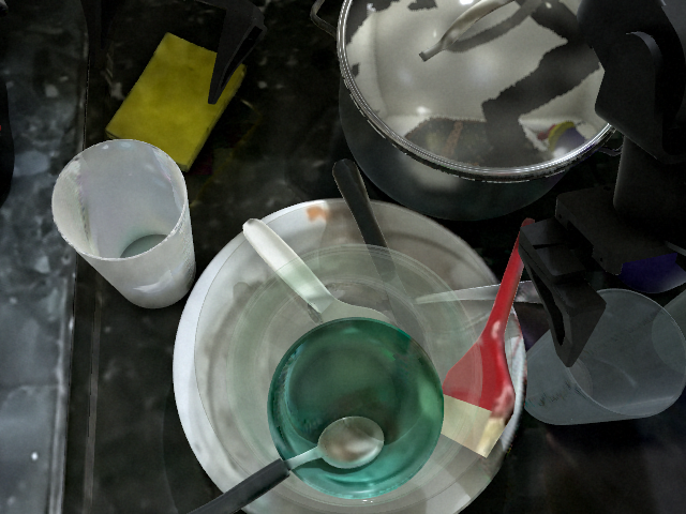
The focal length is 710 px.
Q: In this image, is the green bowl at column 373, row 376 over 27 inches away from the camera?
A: No.
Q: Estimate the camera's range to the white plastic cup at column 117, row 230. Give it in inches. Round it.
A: About 22 inches.
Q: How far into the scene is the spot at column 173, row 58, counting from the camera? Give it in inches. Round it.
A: About 25 inches.
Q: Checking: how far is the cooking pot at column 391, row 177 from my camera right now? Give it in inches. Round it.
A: About 23 inches.
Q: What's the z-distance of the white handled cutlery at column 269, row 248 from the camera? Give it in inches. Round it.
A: About 21 inches.
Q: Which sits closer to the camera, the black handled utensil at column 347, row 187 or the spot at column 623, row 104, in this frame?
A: The spot at column 623, row 104.
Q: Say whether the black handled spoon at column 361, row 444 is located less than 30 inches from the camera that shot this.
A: Yes.
